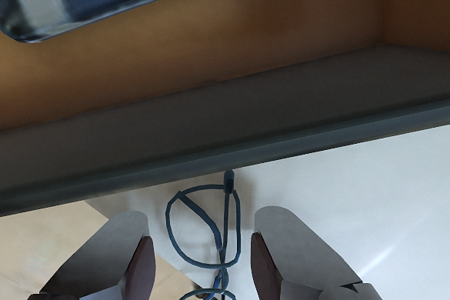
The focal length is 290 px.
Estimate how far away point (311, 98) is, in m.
0.086
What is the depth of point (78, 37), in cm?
13.4
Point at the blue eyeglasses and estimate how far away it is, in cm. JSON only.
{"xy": [228, 179], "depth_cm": 14.6}
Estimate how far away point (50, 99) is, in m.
0.145
